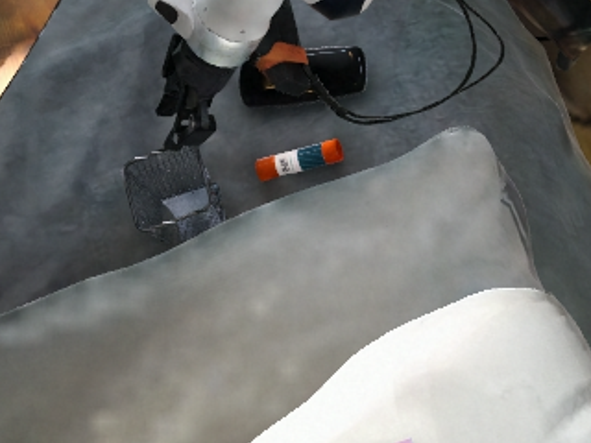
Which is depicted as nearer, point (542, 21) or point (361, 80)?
point (361, 80)

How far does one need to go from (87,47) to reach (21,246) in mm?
286

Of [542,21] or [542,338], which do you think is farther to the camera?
[542,21]

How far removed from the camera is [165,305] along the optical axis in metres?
3.091

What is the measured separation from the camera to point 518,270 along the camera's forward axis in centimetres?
316.1

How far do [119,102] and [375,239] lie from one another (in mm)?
482

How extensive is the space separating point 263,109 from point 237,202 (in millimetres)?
126

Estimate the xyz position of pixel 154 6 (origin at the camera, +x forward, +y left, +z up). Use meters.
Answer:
(3.137, 0.159, 0.242)

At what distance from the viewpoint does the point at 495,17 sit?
11.658ft

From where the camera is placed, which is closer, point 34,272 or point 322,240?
point 322,240

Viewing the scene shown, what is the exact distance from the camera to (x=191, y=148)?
130.50 inches

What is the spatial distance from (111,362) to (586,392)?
1.713 feet

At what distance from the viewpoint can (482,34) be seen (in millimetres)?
3479

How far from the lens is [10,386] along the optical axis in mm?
3068

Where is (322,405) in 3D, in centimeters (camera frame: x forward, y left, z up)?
(295.3, -2.8, -19.5)

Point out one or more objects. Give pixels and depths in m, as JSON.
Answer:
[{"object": "mesh pen holder", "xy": [192, 218], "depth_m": 3.375}, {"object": "orange glue stick", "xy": [318, 157], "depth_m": 3.331}]

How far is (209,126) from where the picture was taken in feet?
10.452

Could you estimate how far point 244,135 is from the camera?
11.169 feet
